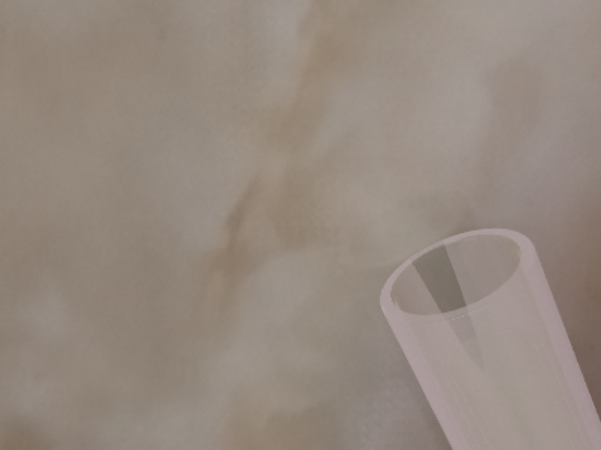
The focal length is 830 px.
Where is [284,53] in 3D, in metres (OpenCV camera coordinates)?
(-0.001, -0.016, 0.077)

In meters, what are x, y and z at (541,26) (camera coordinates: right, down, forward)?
(0.023, -0.019, 0.082)

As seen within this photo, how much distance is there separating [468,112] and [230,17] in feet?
0.08

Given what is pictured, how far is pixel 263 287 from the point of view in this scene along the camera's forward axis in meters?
0.08

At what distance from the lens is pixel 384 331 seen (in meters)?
0.09

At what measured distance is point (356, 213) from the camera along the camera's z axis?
83 millimetres

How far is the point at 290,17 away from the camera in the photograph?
76 millimetres

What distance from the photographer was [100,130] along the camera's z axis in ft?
0.25

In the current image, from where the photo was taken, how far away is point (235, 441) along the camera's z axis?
0.09 m

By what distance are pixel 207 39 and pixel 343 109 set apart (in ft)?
0.05

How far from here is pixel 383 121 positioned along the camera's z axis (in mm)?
81

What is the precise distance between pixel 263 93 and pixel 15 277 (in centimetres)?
2.9

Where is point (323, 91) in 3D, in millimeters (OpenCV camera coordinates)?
(2, -12, 79)

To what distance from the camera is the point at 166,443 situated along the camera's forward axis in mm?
86

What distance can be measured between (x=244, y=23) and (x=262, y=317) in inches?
1.14

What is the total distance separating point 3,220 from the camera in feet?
0.25
